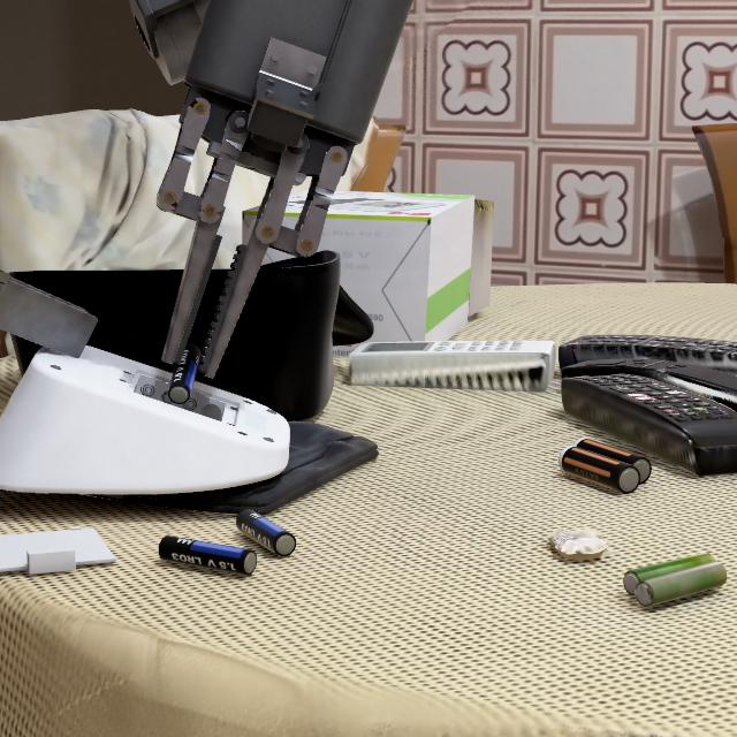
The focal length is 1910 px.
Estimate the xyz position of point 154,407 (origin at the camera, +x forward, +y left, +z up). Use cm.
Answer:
(86.0, 9.6, -1.7)

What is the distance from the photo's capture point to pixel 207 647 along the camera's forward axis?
69.1 centimetres

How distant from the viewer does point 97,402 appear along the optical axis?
2.804 feet

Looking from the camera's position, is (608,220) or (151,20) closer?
(151,20)

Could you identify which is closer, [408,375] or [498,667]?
[498,667]

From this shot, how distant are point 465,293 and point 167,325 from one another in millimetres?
405

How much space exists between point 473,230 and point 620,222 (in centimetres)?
92.4

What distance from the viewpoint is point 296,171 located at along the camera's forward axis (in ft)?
2.91

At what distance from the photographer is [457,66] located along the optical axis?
236.4 centimetres

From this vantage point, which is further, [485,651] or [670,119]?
[670,119]

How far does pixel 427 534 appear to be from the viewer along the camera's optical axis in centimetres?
83.8

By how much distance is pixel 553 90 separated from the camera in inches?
91.24

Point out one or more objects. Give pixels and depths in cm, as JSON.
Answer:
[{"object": "black-blue battery", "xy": [191, 352], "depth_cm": 90.7}, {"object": "black remote", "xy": [701, 441], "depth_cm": 94.1}, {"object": "white battery cover", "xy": [22, 545], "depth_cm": 81.3}, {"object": "white remote", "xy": [365, 365], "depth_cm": 117.3}]

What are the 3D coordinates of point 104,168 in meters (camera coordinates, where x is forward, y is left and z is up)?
(1.548, 0.214, 0.162)

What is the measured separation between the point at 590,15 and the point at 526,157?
187 millimetres

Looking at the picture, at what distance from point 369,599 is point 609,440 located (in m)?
0.32

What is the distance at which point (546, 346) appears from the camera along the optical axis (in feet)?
3.87

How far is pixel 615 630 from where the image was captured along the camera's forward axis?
2.318ft
